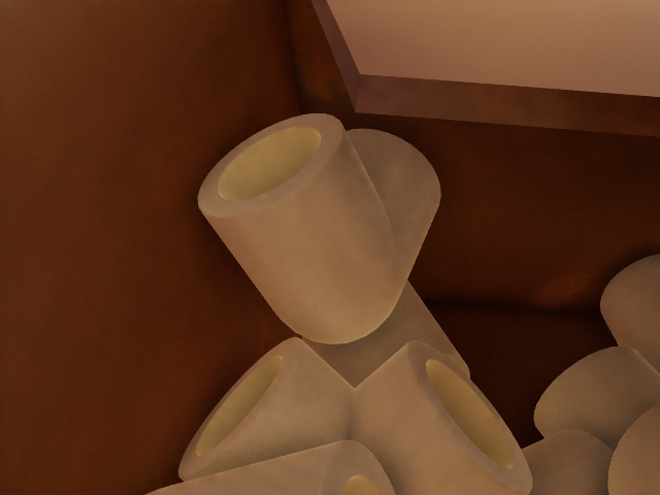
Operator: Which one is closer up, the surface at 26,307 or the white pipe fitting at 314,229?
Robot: the surface at 26,307
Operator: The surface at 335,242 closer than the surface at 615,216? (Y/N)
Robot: Y
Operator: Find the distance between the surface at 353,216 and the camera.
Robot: 12.1 cm
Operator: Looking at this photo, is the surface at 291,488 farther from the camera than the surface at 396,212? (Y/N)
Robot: N
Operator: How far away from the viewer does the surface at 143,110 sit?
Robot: 11.7 cm
